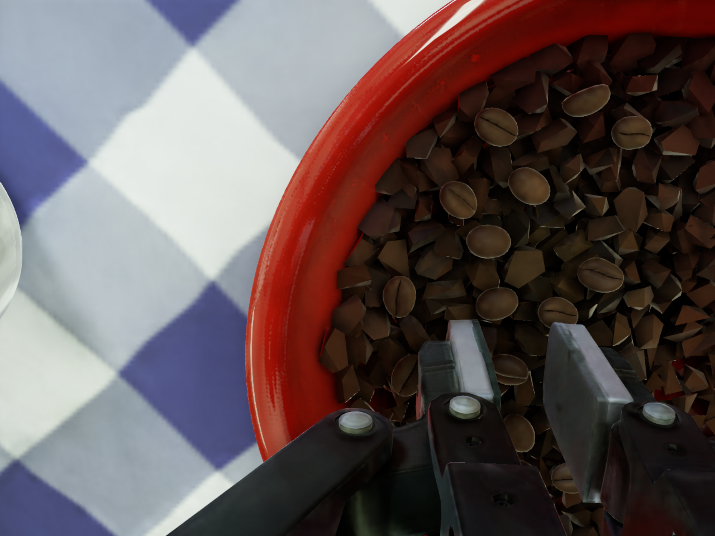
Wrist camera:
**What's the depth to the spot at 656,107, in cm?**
approximately 16.2 centimetres

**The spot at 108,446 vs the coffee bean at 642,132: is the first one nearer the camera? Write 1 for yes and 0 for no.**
0

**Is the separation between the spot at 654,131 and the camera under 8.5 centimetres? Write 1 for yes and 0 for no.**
0

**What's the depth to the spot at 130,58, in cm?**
approximately 18.1 centimetres

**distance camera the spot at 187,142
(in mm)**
approximately 187 millimetres

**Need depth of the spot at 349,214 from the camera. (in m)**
approximately 0.161 metres

